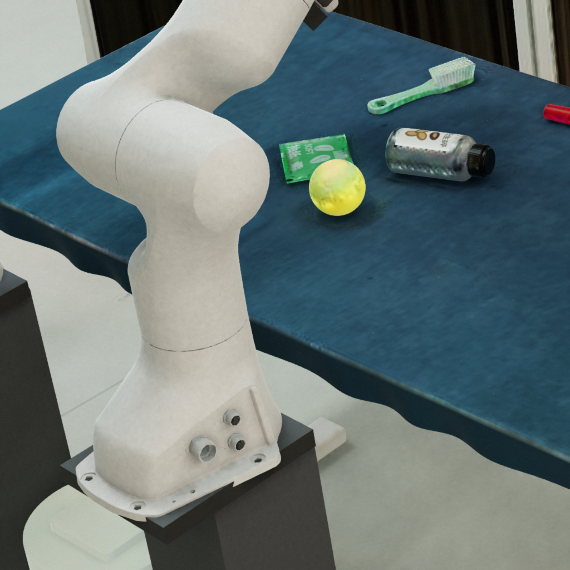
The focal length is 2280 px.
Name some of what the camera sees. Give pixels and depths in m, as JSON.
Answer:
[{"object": "yellow ball", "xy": [348, 192], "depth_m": 2.706}, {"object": "light green brush", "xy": [451, 69], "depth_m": 2.970}, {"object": "bottle", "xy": [419, 158], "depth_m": 2.763}]

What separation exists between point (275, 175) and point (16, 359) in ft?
1.322

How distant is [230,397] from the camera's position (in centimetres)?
227.7

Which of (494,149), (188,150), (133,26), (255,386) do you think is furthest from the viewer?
(133,26)

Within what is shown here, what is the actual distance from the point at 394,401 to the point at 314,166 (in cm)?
47.8

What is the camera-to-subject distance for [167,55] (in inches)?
85.84

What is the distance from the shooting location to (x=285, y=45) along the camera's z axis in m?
2.198

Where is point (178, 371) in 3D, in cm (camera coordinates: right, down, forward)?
(-10.6, 8.5, 226.5)

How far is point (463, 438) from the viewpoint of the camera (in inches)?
94.85

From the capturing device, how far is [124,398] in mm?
2294

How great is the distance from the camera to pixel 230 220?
2.121m

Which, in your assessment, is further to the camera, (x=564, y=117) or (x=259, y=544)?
(x=564, y=117)

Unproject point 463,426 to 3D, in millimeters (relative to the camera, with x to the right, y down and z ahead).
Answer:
(188, 148, 2389)

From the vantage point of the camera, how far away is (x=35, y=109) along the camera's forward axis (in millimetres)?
3113

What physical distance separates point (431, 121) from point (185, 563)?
2.533 ft

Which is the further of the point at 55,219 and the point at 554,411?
the point at 55,219

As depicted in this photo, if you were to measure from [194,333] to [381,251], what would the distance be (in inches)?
18.59

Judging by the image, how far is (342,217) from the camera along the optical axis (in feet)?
8.996
